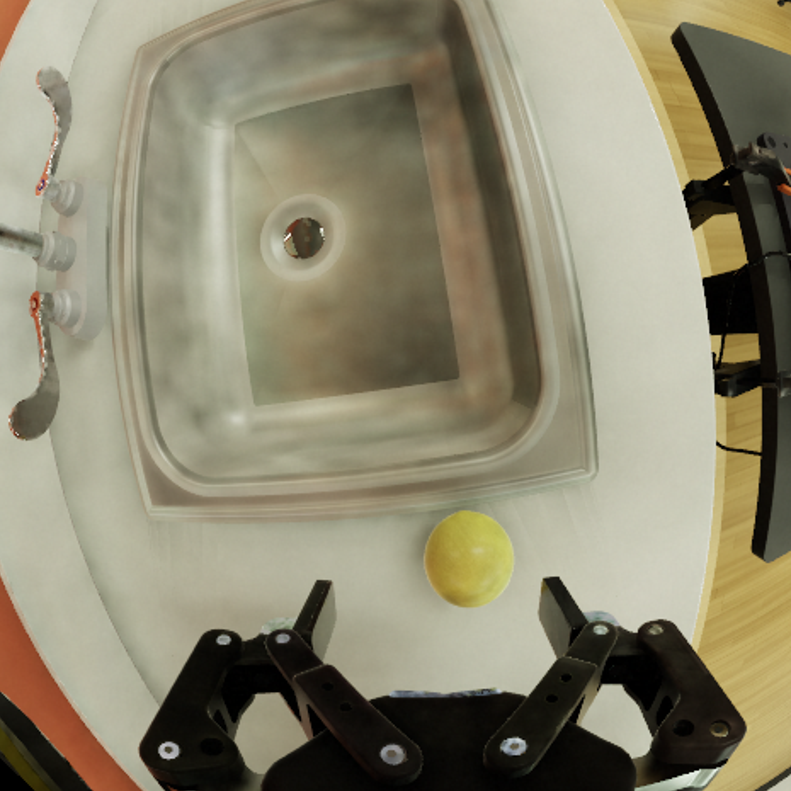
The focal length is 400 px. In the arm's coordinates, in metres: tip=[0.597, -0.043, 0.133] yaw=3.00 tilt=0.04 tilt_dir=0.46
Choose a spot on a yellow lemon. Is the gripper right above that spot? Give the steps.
Yellow lemon: pixel (477, 563)
Going straight down, the gripper lands at: (435, 500)
Gap right in the image ~ 0.023 m
Gap up in the image ~ -0.021 m
Image right, in the arm's axes = (cos(yaw), sin(yaw)) = (cos(3.00), sin(3.00)) = (-0.990, 0.141)
Image up, in the arm's axes = (-sin(yaw), cos(yaw)) = (-0.141, -0.990)
Move = gap right * image right + gap up * image up = 0.023 * (-0.990, 0.141) + (-0.021) * (-0.141, -0.990) = (-0.020, 0.024) m
New position = tip + move = (0.597, -0.043) + (-0.020, 0.024) = (0.577, -0.019) m
Length of the move = sqrt((-0.020)**2 + 0.024**2) = 0.031 m
Lined up (within 0.02 m)? 0.031 >= 0.02, so no
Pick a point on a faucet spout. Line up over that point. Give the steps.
Faucet spout: pixel (29, 247)
Going straight down, the gripper lands at: (435, 500)
Gap right in the image ~ -0.311 m
Gap up in the image ~ 0.183 m
Image right, in the arm's axes = (cos(yaw), sin(yaw)) = (cos(3.00), sin(3.00)) = (-0.990, 0.141)
Image up, in the arm's axes = (-sin(yaw), cos(yaw)) = (-0.141, -0.990)
Move = gap right * image right + gap up * image up = -0.311 * (-0.990, 0.141) + 0.183 * (-0.141, -0.990) = (0.282, -0.225) m
New position = tip + move = (0.597, -0.043) + (0.282, -0.225) = (0.879, -0.268) m
Length of the move = sqrt(0.282**2 + (-0.225)**2) = 0.361 m
Lined up to begin with (within 0.02 m)? 0.361 >= 0.02, so no
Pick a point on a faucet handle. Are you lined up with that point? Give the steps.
Faucet handle: pixel (62, 97)
Going straight down, the gripper lands at: (435, 500)
Gap right in the image ~ -0.313 m
Gap up in the image ~ 0.319 m
Image right, in the arm's axes = (cos(yaw), sin(yaw)) = (cos(3.00), sin(3.00)) = (-0.990, 0.141)
Image up, in the arm's axes = (-sin(yaw), cos(yaw)) = (-0.141, -0.990)
Move = gap right * image right + gap up * image up = -0.313 * (-0.990, 0.141) + 0.319 * (-0.141, -0.990) = (0.265, -0.360) m
New position = tip + move = (0.597, -0.043) + (0.265, -0.360) = (0.862, -0.403) m
Length of the move = sqrt(0.265**2 + (-0.360)**2) = 0.447 m
Lined up (within 0.02 m)? 0.447 >= 0.02, so no
